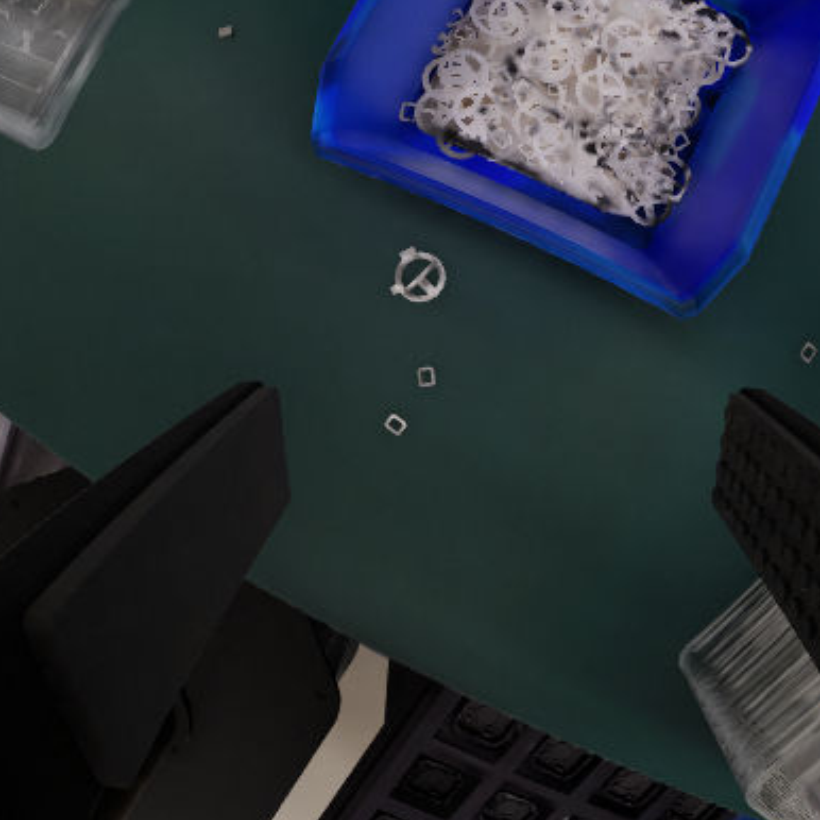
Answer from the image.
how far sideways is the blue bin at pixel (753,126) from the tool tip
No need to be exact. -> 7 centimetres right to line up with the blue bin at pixel (753,126).
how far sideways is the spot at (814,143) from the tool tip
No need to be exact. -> 12 centimetres right to line up with the spot at (814,143).
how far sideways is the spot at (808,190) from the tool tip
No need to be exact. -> 11 centimetres right to line up with the spot at (808,190).
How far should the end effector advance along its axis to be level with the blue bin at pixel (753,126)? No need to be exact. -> Estimated 8 centimetres.
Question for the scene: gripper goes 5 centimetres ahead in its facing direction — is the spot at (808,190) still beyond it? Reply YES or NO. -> YES
